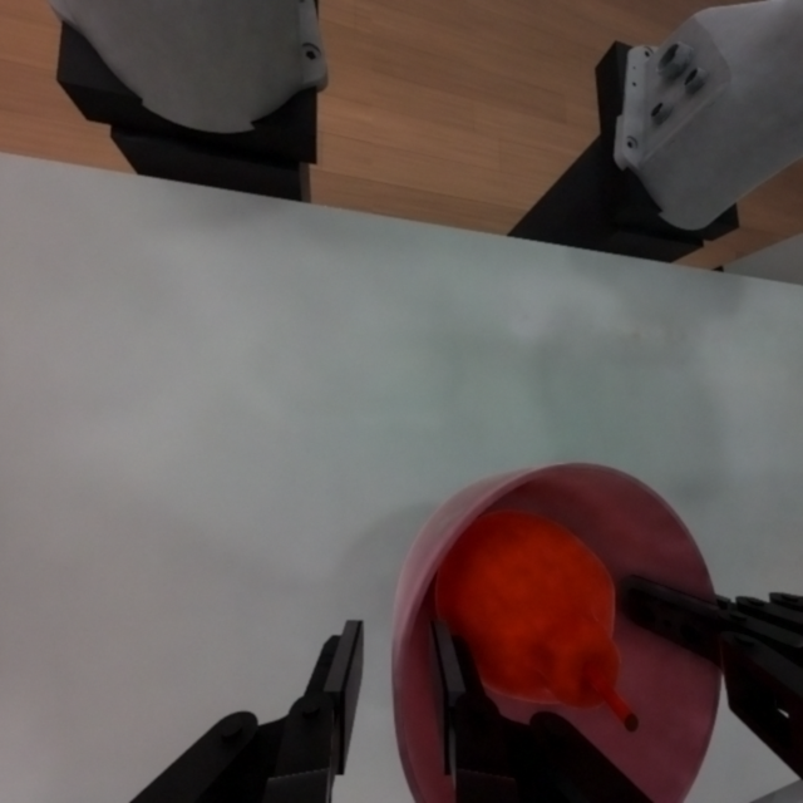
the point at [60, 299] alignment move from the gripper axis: 24 cm to the left; 18 cm up
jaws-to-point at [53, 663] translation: 22 cm to the left; 6 cm down; 8 cm forward
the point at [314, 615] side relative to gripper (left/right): Left
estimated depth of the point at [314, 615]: 24 cm
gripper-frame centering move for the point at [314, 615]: 7 cm to the left; 6 cm down
